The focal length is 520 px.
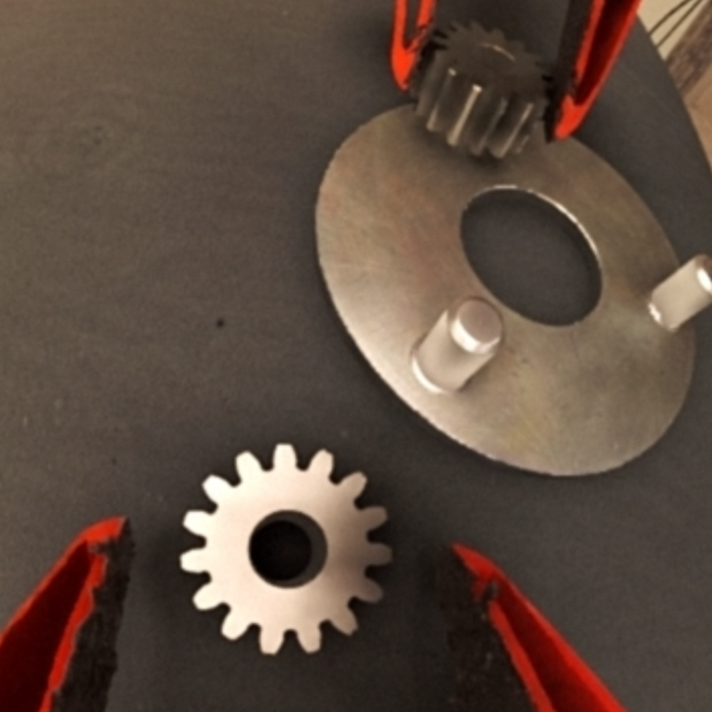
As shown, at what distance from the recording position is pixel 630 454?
5.40 inches

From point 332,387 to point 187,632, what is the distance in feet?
0.236

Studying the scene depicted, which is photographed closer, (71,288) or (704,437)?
(71,288)

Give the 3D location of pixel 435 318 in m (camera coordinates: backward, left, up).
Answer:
(-0.140, -0.022, 0.010)

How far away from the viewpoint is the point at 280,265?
0.147m

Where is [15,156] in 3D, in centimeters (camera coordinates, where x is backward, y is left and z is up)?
(-14.8, 11.6, 7.6)

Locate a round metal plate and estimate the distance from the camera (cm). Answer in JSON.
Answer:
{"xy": [613, 375], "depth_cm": 14.6}

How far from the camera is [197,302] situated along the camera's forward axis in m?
0.138

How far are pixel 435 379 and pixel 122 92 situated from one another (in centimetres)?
15.3

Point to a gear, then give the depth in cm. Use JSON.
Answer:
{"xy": [332, 577], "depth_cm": 9.4}

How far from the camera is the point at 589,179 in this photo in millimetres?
177

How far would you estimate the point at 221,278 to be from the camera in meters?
0.142

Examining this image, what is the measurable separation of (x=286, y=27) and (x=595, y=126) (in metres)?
0.139

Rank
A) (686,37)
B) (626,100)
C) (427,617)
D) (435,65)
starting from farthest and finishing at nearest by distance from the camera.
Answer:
(686,37), (626,100), (435,65), (427,617)

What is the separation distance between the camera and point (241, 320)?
0.453 feet

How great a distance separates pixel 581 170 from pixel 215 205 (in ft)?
0.434

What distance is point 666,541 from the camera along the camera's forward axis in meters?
0.139

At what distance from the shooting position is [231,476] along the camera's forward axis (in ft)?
0.401

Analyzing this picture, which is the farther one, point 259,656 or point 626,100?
point 626,100
